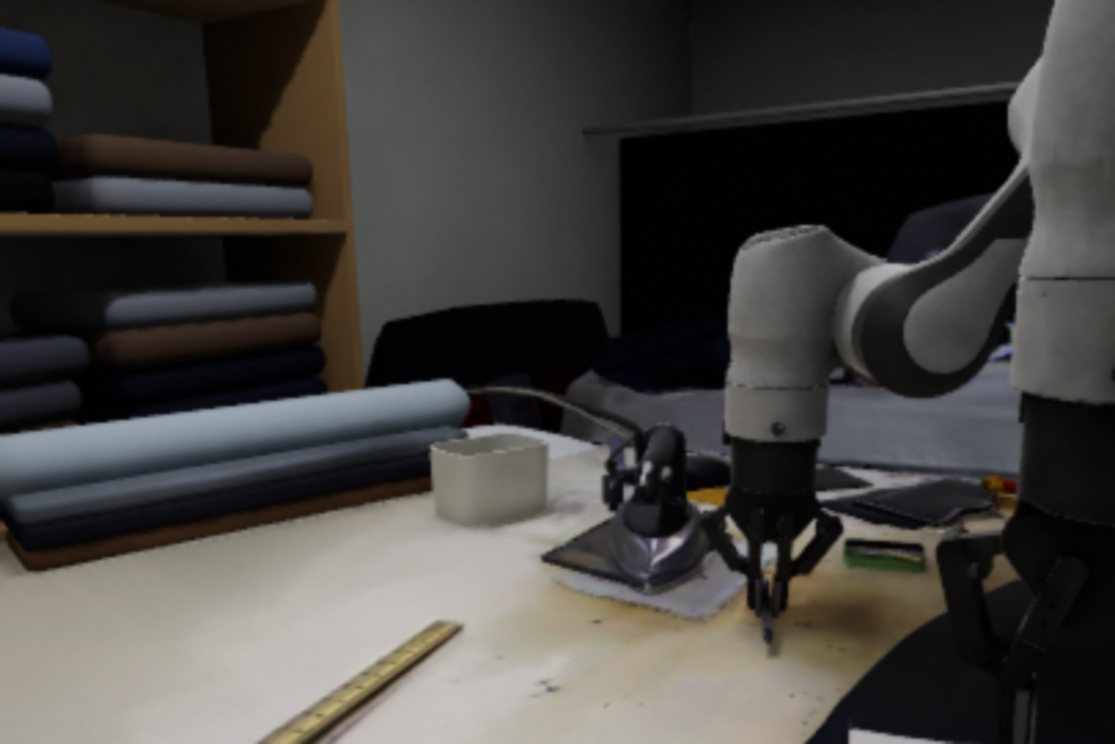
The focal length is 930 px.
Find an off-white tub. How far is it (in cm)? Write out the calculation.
Pixel: (476, 495)
Endpoints: (434, 484), (549, 475)
Apparent size = sqrt((549 - 434)**2 + (484 - 475)**2) = 115 px
Physical size ~ 15.6 cm
Distance from the camera = focal length * physical size / apparent size = 930 * 15.6 / 115 = 126.2 cm
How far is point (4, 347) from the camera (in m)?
1.29
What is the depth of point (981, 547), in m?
0.42
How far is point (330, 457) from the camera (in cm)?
129.2
